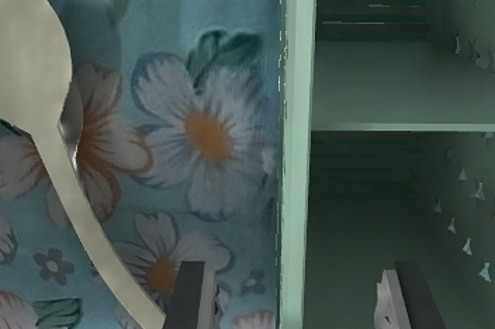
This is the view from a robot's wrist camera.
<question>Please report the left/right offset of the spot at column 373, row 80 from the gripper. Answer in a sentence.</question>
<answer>Centering the tool tip on the spot at column 373, row 80 calls for a sideways translation of 22 mm right.</answer>
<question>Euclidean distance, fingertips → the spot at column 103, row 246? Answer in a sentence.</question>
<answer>From the fingertips, the distance to the spot at column 103, row 246 comes to 144 mm.</answer>
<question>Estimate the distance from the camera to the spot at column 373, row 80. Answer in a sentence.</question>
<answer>The camera is separated from the spot at column 373, row 80 by 146 mm.</answer>
